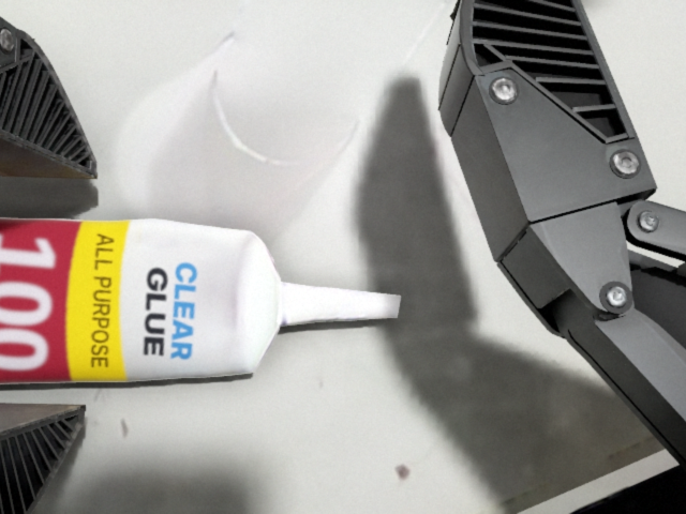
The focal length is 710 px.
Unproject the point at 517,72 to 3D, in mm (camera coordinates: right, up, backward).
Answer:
(31, 33, -126)

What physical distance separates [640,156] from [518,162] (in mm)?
21

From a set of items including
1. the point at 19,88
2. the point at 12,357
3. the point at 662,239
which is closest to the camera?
the point at 662,239

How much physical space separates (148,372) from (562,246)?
0.395 ft

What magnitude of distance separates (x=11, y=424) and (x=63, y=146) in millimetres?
66

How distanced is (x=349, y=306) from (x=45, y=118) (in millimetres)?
90

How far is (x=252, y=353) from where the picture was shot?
194 millimetres

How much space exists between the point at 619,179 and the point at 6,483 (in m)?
0.14

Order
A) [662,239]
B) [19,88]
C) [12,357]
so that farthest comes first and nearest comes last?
[12,357], [19,88], [662,239]

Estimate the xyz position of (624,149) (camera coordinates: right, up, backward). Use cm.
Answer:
(4.9, 1.9, -12.2)

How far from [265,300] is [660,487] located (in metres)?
0.12

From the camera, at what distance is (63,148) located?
17.2cm

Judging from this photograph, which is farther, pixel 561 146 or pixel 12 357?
pixel 12 357

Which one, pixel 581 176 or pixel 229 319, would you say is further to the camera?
pixel 229 319

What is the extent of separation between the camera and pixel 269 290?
0.20 meters

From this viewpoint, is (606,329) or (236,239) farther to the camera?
(236,239)

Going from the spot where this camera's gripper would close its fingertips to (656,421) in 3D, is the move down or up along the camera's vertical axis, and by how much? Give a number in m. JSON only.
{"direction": "down", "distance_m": 0.020}

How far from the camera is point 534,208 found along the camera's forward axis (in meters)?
0.12

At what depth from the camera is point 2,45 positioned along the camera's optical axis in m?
0.14

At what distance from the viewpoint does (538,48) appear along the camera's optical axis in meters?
0.13

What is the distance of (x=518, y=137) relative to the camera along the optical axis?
122 millimetres

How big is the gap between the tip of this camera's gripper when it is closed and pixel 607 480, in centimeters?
16.7

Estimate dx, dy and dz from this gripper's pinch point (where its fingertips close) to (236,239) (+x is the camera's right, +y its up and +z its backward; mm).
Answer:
(49, 14, -1)

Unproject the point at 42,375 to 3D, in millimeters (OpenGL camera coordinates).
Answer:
(-80, -32, -190)

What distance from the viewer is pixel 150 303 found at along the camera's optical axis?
0.19 m

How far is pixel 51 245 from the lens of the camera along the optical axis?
0.619 feet
